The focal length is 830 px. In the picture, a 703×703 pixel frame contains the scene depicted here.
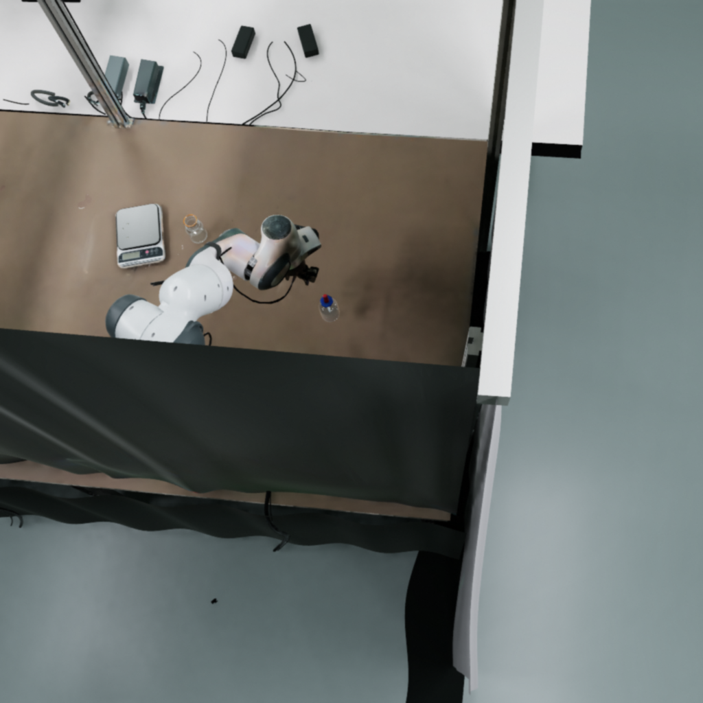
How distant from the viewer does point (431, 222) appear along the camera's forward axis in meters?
2.502

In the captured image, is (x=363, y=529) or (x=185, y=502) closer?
(x=363, y=529)

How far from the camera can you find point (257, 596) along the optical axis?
9.444ft

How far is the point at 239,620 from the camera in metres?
2.856

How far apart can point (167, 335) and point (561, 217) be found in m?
2.058

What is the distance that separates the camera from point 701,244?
10.391 ft

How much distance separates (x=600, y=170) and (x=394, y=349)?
1473 mm

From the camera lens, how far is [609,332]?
3083 mm

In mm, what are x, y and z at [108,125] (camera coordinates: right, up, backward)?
(-806, 747, -2734)

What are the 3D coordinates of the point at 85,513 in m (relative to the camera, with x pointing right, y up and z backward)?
(-0.901, -0.548, -2.797)

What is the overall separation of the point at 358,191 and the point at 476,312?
2.654 ft

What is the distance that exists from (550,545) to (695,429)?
0.671 metres

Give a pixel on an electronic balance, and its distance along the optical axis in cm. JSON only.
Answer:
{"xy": [136, 231], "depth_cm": 254.9}

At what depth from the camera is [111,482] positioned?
2319mm

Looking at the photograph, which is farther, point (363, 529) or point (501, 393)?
point (363, 529)

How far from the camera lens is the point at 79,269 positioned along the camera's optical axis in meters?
2.560

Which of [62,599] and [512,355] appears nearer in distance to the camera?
[512,355]

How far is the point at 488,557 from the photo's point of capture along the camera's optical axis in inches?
112.23
